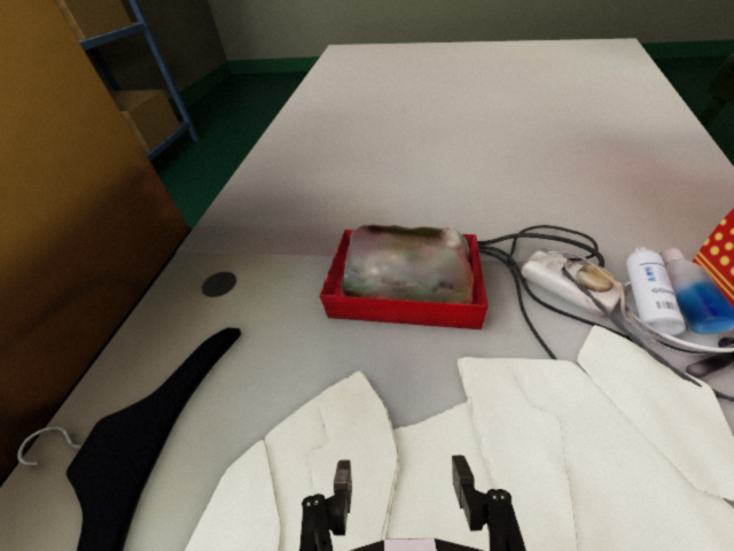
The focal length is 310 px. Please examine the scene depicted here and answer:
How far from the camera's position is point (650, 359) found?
0.362 metres

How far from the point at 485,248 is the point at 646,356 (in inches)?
9.40

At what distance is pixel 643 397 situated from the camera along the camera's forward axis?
0.331 meters

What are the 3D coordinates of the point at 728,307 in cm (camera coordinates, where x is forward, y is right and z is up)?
(35.9, 42.2, -3.7)

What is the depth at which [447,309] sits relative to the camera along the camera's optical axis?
0.388 meters

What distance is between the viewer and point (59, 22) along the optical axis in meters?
0.378

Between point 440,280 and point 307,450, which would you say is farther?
point 440,280

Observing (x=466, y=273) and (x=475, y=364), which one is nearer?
(x=475, y=364)

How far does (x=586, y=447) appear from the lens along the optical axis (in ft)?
1.000

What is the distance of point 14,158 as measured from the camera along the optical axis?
1.107 feet

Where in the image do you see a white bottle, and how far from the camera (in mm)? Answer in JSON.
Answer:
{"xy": [651, 305], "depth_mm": 380}

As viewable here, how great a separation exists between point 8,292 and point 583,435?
24.61 inches

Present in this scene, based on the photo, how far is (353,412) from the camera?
33.5cm

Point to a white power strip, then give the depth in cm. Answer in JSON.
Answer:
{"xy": [531, 269], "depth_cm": 44.6}

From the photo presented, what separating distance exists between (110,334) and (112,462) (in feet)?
0.709

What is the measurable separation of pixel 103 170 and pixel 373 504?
54.6 centimetres

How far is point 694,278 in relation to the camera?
15.25 inches

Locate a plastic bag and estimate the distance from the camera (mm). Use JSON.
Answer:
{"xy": [369, 270], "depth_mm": 398}

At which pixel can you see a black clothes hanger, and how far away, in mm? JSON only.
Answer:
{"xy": [107, 479], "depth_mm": 301}

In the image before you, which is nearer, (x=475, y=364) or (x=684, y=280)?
(x=475, y=364)

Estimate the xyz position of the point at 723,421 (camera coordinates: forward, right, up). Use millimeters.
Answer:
(312, 360, -148)
